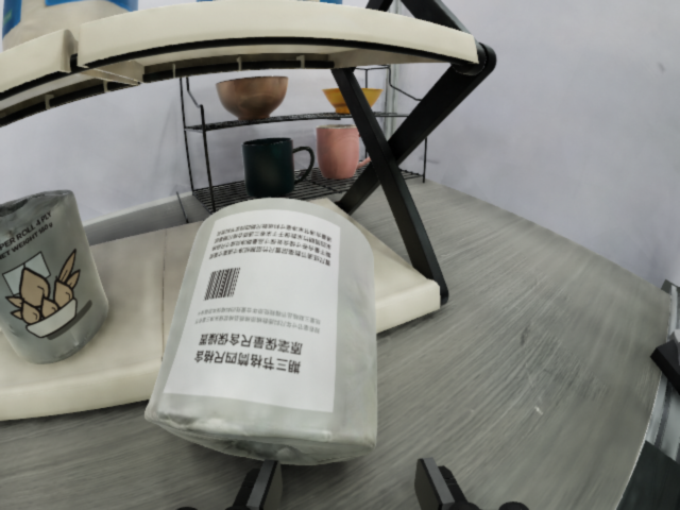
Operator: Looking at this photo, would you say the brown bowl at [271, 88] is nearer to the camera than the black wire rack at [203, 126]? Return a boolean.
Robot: False
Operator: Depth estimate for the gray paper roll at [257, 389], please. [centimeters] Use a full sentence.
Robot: The estimated depth of the gray paper roll at [257, 389] from the camera is 9.5 cm.
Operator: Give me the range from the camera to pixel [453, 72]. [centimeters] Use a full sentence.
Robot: The distance from the camera to pixel [453, 72] is 21.2 cm.
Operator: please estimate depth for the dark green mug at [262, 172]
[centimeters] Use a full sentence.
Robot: From the lens, the dark green mug at [262, 172] is about 47.2 cm away.
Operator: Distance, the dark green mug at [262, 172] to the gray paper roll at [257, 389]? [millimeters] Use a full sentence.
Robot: The vector from the dark green mug at [262, 172] to the gray paper roll at [257, 389] has a length of 425 mm.
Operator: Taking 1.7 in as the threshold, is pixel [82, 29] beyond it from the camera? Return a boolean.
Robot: True
